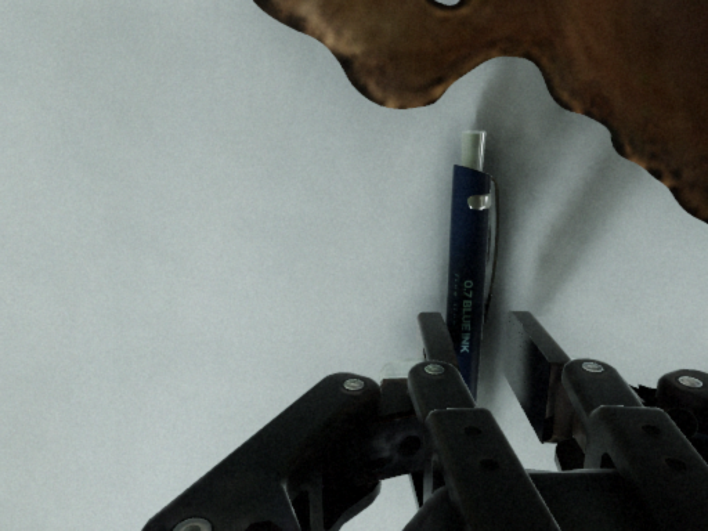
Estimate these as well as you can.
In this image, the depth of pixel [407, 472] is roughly 4.8 inches.
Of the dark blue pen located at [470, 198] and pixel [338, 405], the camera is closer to pixel [338, 405].
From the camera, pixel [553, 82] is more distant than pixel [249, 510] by 0.9 inches.
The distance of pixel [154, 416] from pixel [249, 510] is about 4.6 inches.
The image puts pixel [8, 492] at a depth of 7.7 inches.
